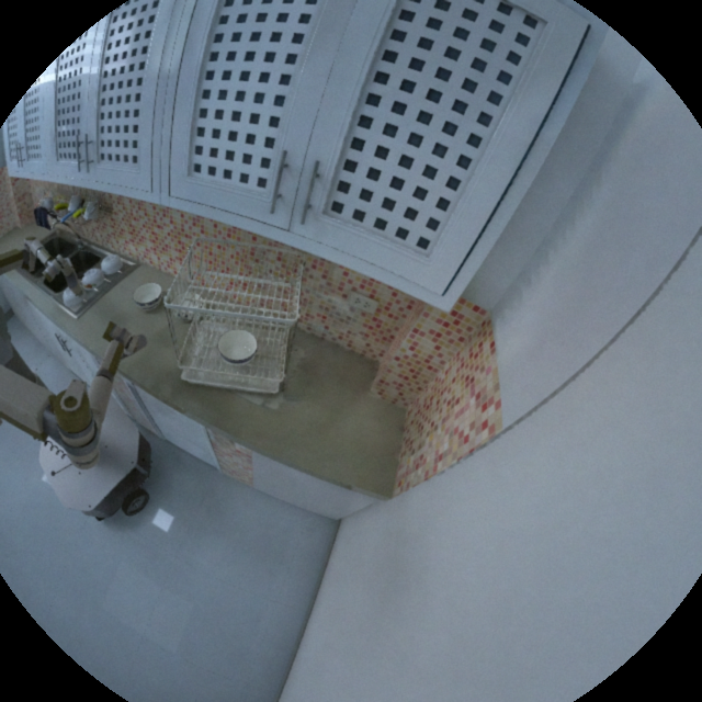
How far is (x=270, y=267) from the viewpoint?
111.6 centimetres

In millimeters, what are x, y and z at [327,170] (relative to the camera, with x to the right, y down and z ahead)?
(-49, -374, 512)

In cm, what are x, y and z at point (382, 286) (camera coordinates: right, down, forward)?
(11.7, -24.1, 105.2)

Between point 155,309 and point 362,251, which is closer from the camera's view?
point 362,251

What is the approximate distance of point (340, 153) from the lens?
484mm

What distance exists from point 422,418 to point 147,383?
1.046m

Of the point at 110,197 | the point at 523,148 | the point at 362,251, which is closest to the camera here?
the point at 523,148

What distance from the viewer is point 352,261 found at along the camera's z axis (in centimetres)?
65.4

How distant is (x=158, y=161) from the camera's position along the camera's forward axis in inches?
21.49

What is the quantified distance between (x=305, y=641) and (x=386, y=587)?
33.52 inches

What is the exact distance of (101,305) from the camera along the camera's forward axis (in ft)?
3.366

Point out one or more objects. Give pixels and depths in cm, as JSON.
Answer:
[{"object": "white dish rack", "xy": [172, 306], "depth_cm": 67.4}, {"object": "cupboard door", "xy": [416, 195], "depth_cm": 51.6}, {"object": "white bowl", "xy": [145, 293], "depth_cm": 113.3}]

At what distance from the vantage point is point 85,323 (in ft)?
3.070

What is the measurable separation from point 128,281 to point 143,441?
2.944 feet

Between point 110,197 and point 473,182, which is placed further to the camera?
point 110,197

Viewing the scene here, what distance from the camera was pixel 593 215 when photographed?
389 mm

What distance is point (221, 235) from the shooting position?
1.060 meters

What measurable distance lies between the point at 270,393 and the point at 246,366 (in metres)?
0.145
